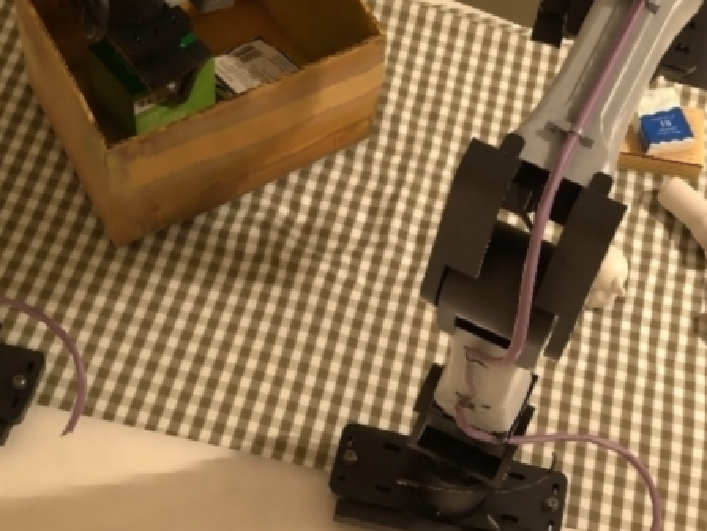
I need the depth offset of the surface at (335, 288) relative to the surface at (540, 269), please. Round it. 49 cm.
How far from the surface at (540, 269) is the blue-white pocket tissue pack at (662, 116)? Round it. 65 cm.
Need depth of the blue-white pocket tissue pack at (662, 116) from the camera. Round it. 129 cm.
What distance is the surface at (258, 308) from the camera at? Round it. 117 cm.
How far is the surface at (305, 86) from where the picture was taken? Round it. 116 cm.
